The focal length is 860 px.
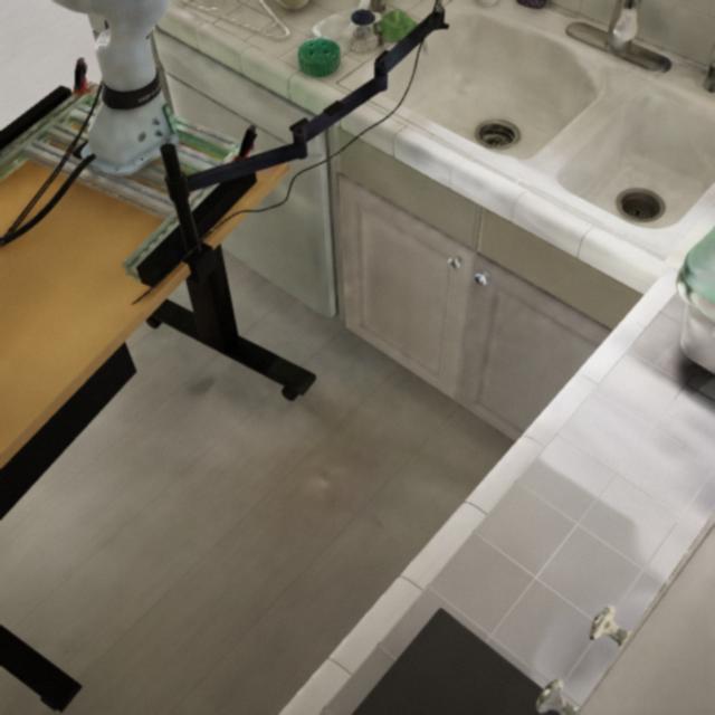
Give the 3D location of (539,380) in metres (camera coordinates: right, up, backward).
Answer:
(0.440, -0.055, -2.075)

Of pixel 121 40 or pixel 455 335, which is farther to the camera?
pixel 455 335

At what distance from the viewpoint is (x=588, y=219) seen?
1675mm

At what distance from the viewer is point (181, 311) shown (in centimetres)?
266.5

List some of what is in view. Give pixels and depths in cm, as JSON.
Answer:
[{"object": "green scrub sponge", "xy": [325, 57], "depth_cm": 194.1}, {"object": "dish brush", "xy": [363, 40], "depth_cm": 200.3}, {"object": "sink cabinet door", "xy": [399, 283], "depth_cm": 222.2}]

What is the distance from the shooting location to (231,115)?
2.22 metres

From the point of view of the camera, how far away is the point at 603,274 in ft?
5.56

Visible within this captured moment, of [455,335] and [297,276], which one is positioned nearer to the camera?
[455,335]

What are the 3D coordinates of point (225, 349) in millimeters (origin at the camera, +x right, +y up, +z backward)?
(-392, 25, -2533)

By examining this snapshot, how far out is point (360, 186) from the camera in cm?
207.4

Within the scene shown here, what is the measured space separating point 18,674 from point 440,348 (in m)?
1.31

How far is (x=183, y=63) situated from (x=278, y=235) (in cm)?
52.9

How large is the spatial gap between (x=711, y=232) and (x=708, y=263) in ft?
0.25

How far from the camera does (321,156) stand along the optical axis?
210.2cm

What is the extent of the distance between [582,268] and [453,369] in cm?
65.5

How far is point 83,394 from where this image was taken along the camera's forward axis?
1.88 meters

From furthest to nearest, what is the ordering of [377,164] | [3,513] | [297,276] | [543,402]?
[297,276], [543,402], [377,164], [3,513]

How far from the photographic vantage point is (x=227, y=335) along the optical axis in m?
2.51
